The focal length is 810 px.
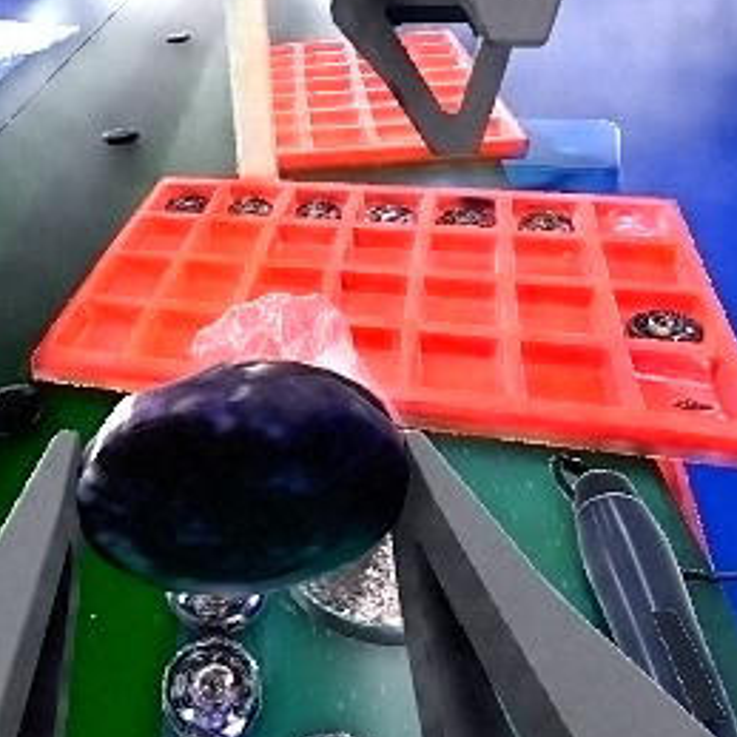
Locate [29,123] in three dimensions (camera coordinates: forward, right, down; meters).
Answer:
(1.143, -0.532, -0.386)

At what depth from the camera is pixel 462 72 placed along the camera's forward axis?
3.927 feet

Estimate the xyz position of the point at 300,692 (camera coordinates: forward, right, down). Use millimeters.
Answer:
(434, -41, 158)

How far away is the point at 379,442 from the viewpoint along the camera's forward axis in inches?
4.44

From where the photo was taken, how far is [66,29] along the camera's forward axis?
1659mm

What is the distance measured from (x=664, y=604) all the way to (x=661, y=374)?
239 mm

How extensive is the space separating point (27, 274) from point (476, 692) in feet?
2.468

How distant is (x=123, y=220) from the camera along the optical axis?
0.861 meters

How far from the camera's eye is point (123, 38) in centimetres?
156.5

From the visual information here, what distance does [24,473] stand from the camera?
542mm

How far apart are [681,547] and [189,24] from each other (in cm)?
150.3

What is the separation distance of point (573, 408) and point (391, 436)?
0.481 metres

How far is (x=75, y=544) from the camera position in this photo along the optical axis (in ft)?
0.372

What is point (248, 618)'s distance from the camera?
45.5 centimetres
